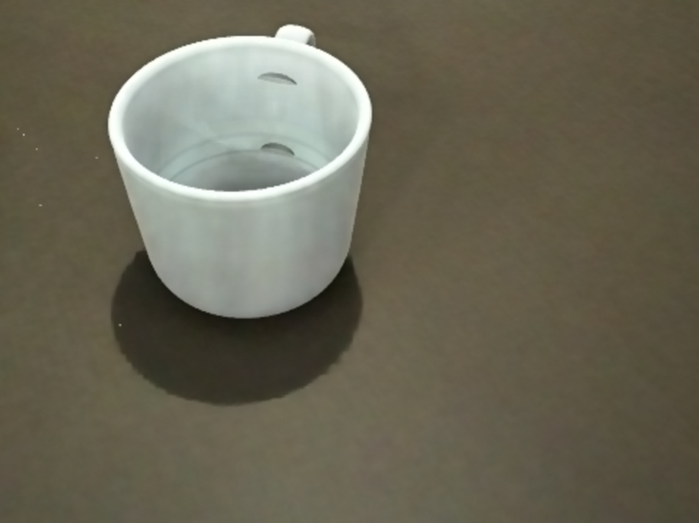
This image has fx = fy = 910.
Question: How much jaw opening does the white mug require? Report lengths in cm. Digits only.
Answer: 8.3

